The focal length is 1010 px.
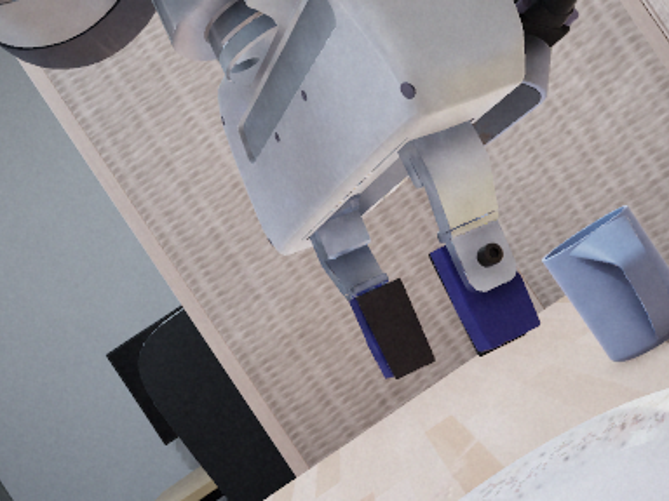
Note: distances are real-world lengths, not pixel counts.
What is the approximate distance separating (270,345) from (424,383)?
214 mm

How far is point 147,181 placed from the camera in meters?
1.38

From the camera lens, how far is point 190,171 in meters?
1.38

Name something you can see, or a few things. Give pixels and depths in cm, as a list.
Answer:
- blue cup (589, 265): 76.0 cm

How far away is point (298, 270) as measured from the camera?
1.38 meters

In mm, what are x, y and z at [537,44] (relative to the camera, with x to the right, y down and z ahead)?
(60, -61, 299)

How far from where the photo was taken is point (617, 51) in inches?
44.74

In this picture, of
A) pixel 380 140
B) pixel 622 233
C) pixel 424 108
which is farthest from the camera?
pixel 622 233

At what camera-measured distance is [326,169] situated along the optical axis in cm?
33.8

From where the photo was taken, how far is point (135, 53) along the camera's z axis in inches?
54.70

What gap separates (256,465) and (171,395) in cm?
24.4

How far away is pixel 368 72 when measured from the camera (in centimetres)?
27.9

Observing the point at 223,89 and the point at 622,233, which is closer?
the point at 223,89

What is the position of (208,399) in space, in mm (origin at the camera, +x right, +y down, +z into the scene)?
(-276, 326, 2224)

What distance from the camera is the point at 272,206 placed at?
41.3cm

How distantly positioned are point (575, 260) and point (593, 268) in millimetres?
15

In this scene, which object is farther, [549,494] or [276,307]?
[276,307]

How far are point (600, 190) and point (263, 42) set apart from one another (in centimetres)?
95.7
